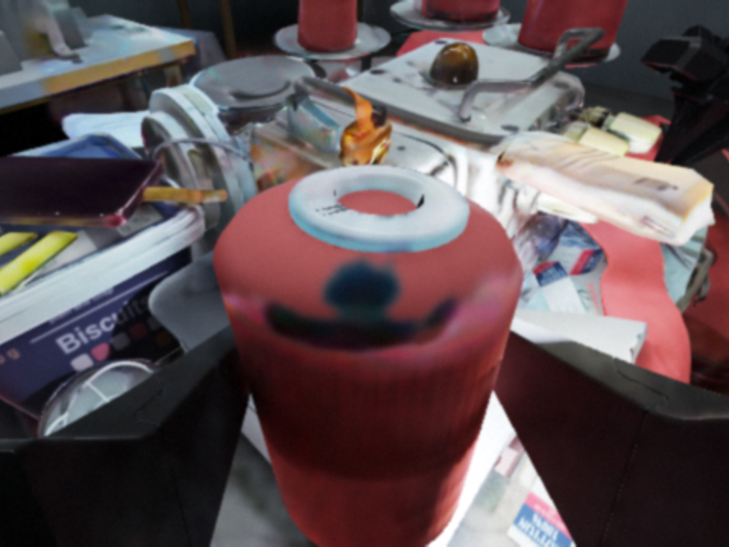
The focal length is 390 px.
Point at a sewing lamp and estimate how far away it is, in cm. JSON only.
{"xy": [646, 213], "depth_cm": 9.4}
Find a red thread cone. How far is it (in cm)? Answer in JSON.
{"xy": [416, 333], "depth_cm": 6.2}
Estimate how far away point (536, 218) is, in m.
0.298
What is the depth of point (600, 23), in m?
0.351
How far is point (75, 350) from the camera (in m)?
0.271
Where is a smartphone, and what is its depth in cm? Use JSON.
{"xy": [9, 189], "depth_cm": 27.5}
